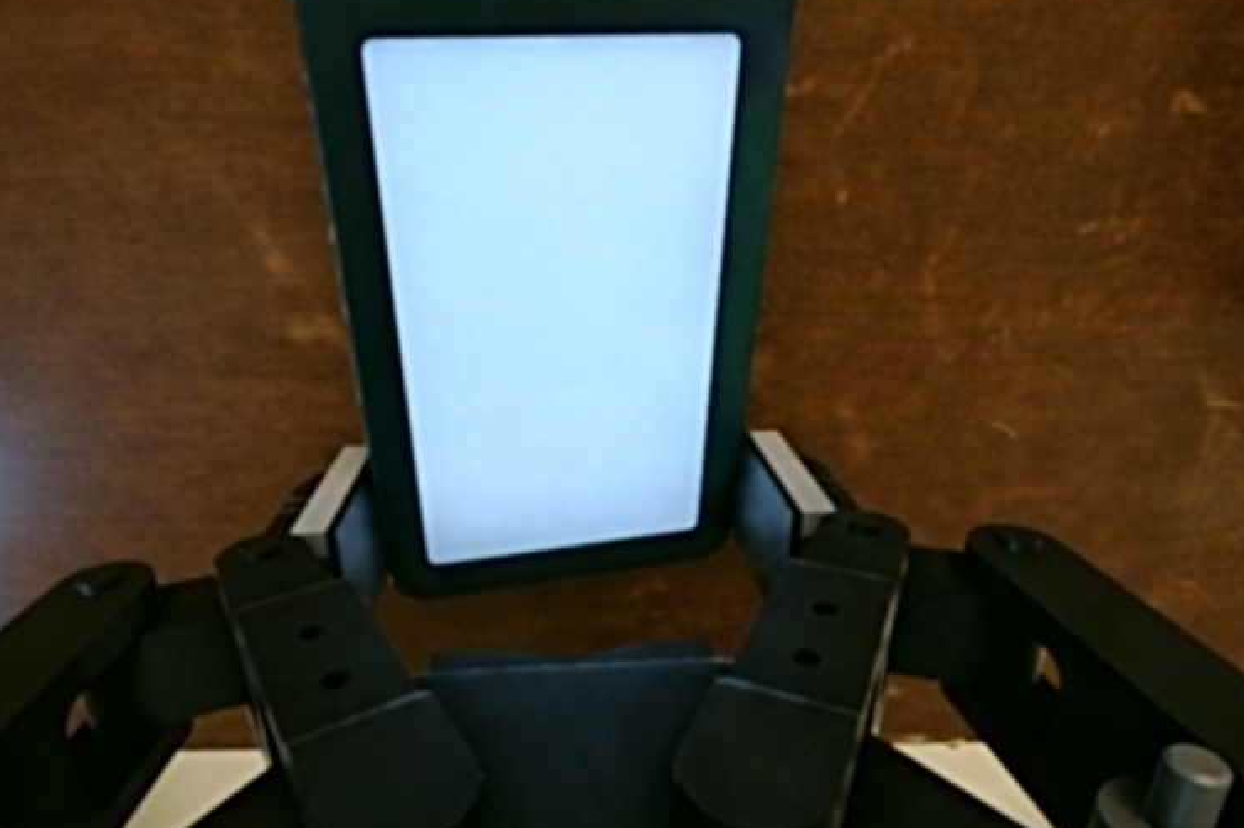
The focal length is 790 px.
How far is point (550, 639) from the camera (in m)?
0.215
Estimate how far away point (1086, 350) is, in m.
0.190
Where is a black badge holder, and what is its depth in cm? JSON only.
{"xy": [552, 294], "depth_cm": 12.6}
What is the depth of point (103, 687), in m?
0.099
